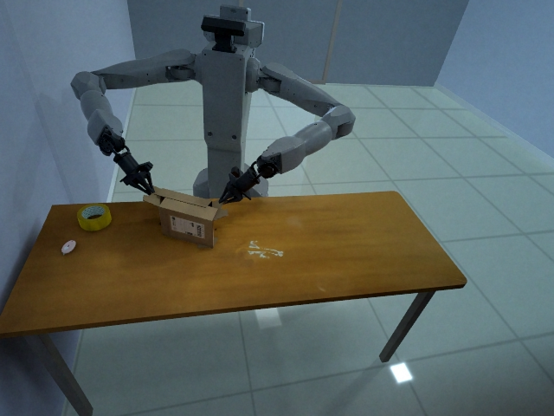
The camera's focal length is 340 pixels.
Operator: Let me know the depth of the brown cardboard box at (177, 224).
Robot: approx. 4.0 ft
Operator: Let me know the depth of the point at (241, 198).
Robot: approx. 3.9 ft
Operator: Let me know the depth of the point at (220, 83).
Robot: approx. 4.9 ft
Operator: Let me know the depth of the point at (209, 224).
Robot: approx. 3.8 ft
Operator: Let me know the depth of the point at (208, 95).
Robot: approx. 5.0 ft
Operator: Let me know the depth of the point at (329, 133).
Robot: approx. 4.2 ft
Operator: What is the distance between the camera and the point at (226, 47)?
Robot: approx. 4.6 ft
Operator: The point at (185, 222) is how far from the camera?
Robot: approx. 3.9 ft
